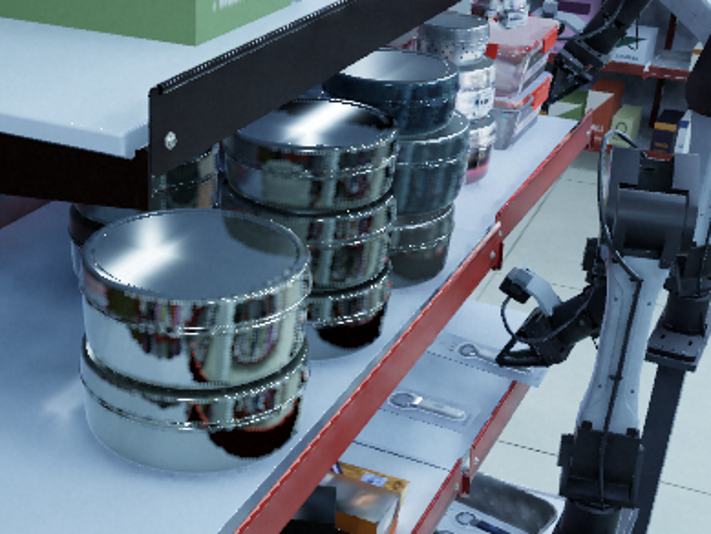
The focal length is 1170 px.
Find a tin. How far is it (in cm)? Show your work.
Position in the image: (220, 267)
Endpoints: (82, 299), (308, 299)
Span in pixels = 308 - 82 = 226 px
Physical span ≈ 17.1 cm
Depth = focal length × physical span / span in pixels = 1170 × 17.1 / 226 = 88.5 cm
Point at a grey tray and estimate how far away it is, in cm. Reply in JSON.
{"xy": [534, 514], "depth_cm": 191.8}
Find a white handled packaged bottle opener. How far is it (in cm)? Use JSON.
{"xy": [477, 350], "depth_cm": 166.2}
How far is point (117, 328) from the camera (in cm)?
86.7
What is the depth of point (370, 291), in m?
1.052
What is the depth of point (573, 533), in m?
1.318
